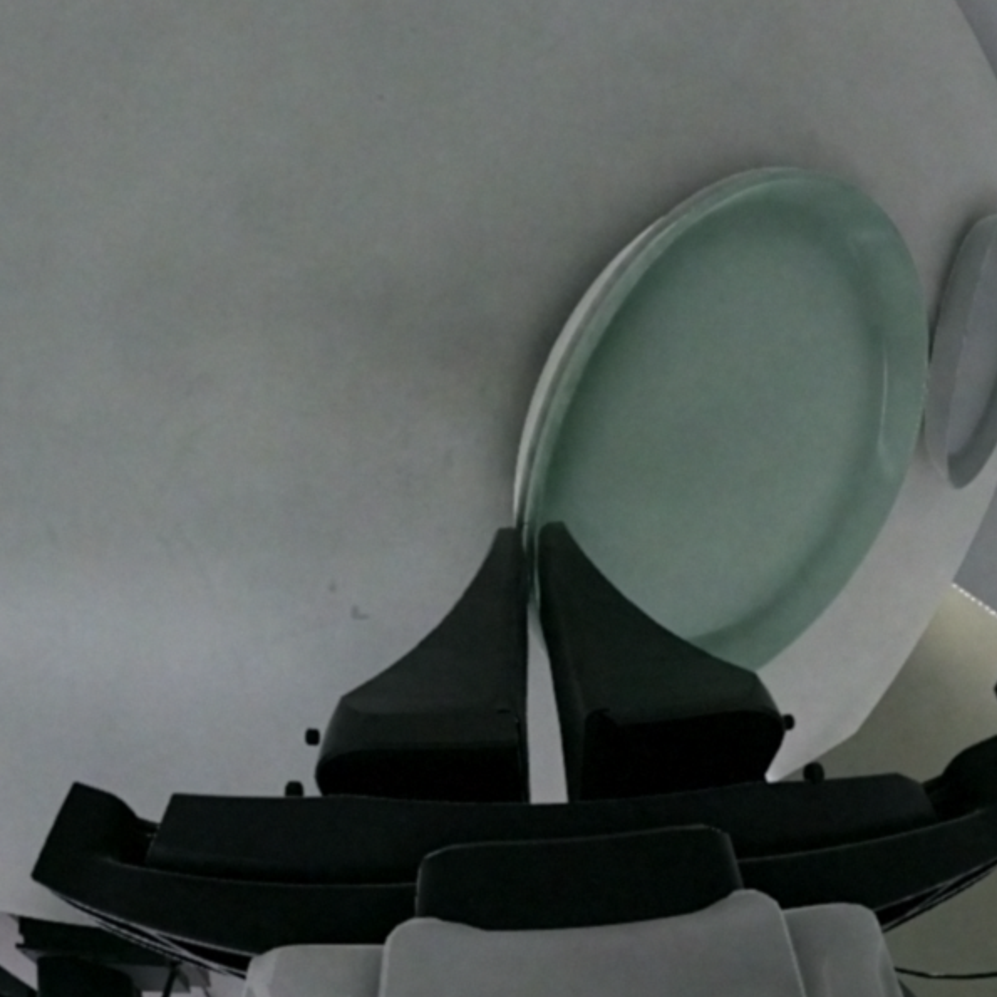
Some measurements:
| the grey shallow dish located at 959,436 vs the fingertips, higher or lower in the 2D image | higher |
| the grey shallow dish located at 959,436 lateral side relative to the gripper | right |
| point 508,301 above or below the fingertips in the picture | above |
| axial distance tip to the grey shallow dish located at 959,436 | 15.2cm |
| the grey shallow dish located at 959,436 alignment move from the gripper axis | right: 30.4cm and down: 2.3cm |
